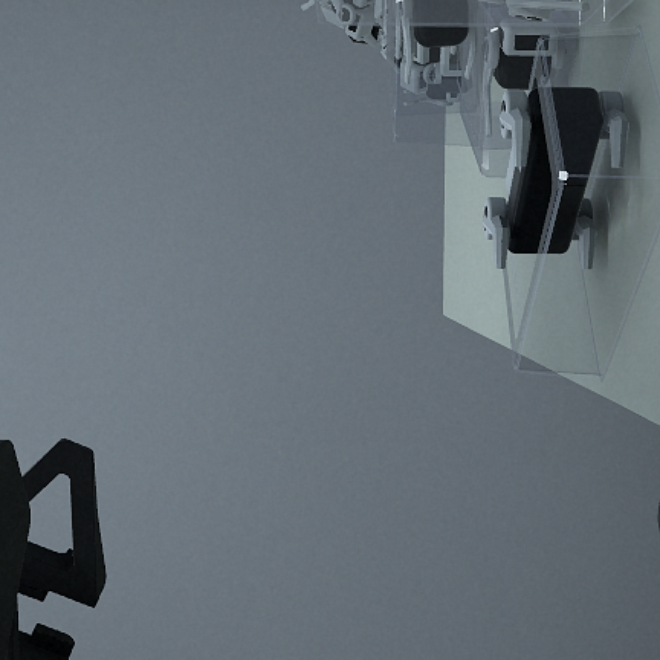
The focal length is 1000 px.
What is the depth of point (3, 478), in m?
0.122
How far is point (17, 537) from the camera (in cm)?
12.7
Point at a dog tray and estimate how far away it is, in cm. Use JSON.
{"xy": [576, 130], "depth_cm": 45.9}
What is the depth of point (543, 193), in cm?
54.1
